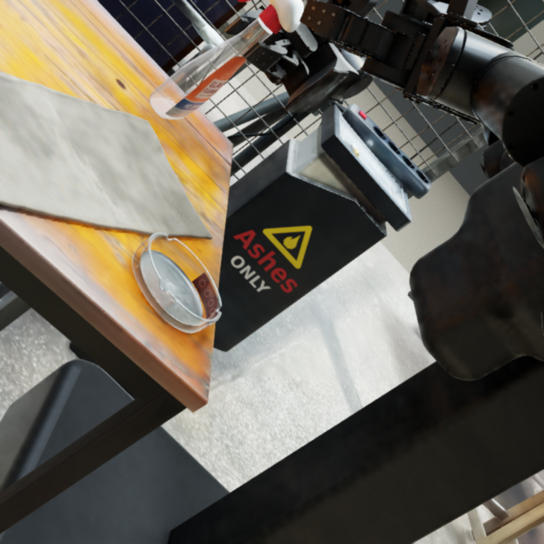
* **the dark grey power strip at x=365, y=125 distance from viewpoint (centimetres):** 204
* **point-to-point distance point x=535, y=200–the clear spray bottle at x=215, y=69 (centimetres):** 54
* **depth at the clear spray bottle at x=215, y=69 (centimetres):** 119
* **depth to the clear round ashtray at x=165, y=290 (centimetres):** 94
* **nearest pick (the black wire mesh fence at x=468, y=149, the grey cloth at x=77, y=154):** grey cloth
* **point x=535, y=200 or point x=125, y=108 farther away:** point x=125, y=108
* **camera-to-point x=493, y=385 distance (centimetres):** 124
